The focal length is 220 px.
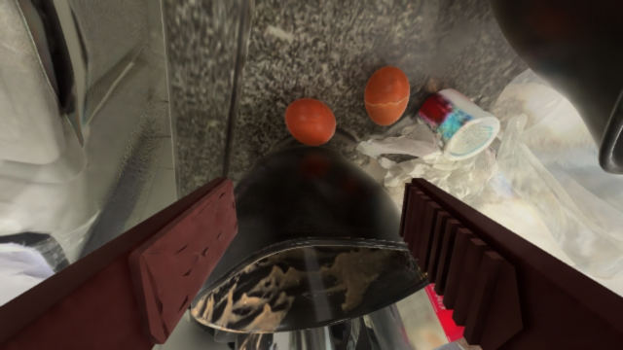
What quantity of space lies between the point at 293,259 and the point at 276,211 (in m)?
0.204

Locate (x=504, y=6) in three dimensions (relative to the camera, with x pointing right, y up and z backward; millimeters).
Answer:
(112, 97, -128)

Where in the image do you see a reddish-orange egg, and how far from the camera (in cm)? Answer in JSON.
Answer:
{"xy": [299, 116], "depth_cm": 20.8}

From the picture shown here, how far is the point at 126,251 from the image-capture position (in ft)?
0.126

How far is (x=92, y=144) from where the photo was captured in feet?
2.000

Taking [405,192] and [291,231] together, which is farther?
[291,231]

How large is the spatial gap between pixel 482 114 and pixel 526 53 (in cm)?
9.7

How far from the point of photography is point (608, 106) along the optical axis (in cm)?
9.3

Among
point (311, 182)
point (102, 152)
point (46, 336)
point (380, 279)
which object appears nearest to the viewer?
point (46, 336)

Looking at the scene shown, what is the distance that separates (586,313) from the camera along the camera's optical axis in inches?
1.06

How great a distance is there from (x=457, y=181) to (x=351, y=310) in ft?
0.761

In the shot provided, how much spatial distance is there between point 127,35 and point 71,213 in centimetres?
58.5

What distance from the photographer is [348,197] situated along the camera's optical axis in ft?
0.546

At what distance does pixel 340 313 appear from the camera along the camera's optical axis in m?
0.293

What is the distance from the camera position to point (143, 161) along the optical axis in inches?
34.18

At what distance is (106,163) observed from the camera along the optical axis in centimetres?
62.4

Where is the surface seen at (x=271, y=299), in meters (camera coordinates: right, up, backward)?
(-0.053, -0.163, -0.290)

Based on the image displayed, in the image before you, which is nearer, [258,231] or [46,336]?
[46,336]
